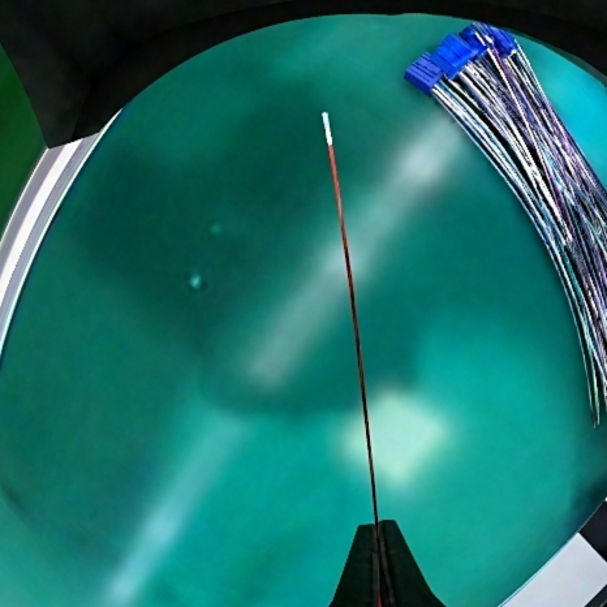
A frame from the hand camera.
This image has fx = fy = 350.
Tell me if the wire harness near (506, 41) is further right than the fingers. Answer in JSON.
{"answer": true}
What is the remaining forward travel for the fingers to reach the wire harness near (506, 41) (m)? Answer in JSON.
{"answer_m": 0.115}
